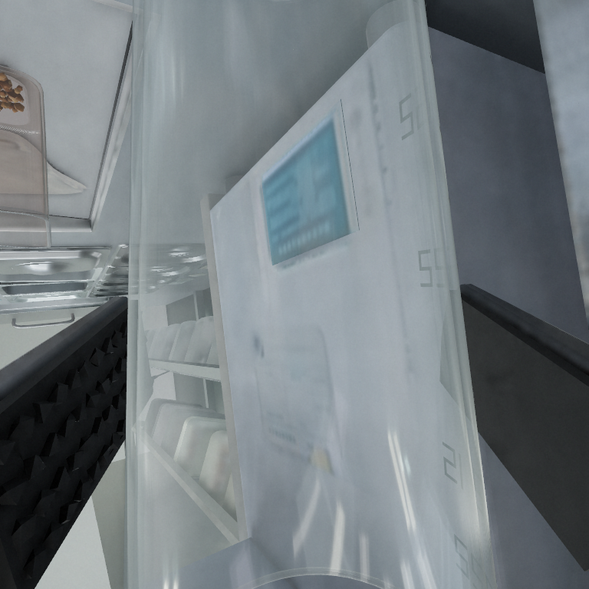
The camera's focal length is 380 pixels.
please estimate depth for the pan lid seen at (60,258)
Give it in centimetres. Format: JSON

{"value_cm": 51.8}

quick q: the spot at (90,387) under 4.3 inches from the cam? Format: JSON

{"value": true}

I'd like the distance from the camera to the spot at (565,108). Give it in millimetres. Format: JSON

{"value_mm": 114}

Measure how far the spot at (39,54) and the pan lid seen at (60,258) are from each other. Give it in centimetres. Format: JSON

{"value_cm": 38.3}

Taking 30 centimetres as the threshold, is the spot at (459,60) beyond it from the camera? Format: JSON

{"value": false}

